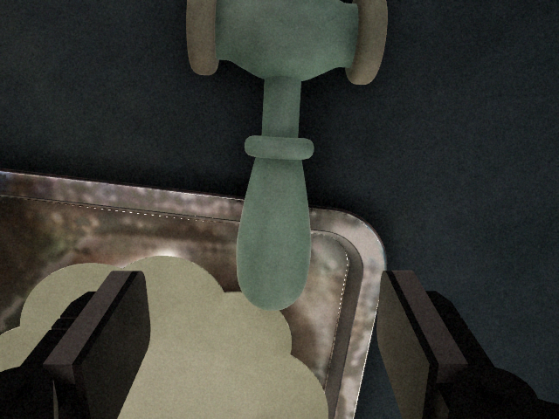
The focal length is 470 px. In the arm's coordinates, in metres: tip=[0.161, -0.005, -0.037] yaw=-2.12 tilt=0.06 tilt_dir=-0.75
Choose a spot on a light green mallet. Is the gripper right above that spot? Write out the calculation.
Light green mallet: at (354, 35)
Going straight down, the gripper lands at: (266, 229)
Error right in the image ≈ 0.031 m
Error up in the image ≈ 0.068 m
Image right, in the arm's axes = (cos(yaw), sin(yaw)) = (cos(-2.12), sin(-2.12)) = (-0.522, -0.853)
Image up, in the arm's axes = (-sin(yaw), cos(yaw)) = (0.853, -0.522)
Move = error right × image right + error up × image up = 0.031 × (-0.522, -0.853) + 0.068 × (0.853, -0.522) = (0.042, -0.062) m
Target = tip + move = (0.161, -0.005) + (0.042, -0.062) = (0.203, -0.067) m
Distance to move = √(0.042² + (-0.062)²) = 0.075 m
Lined up (within 0.02 m)? 0.075 ≥ 0.02, so no
